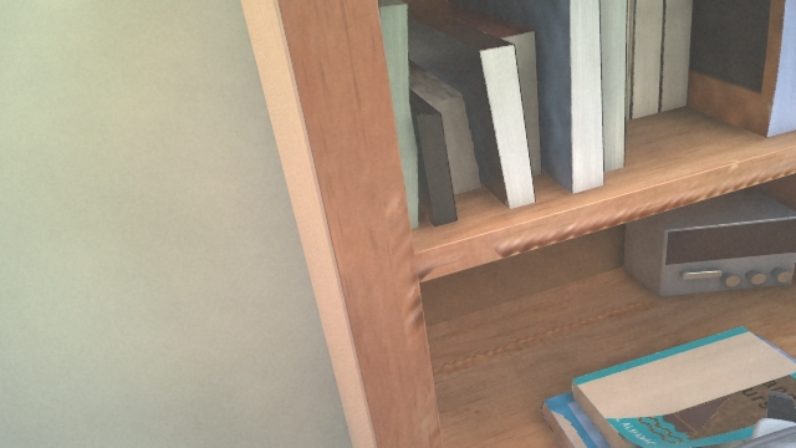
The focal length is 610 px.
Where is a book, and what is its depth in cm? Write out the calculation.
Pixel: (567, 432)
Edges: (557, 437), (586, 416)
Apparent span = √((586 - 557)² + (437 - 416)²) = 36 px
True span ≈ 3.7 cm
Depth = focal length · true span / apparent span = 610 · 3.7 / 36 = 62.7 cm
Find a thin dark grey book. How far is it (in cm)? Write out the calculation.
Pixel: (432, 200)
Edges: (420, 97), (440, 224)
Apparent span = √((440 - 420)² + (224 - 97)²) = 129 px
True span ≈ 8.1 cm
Depth = focal length · true span / apparent span = 610 · 8.1 / 129 = 38.3 cm
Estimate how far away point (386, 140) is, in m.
0.264
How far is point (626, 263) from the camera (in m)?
0.834
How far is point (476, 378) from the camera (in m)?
0.701
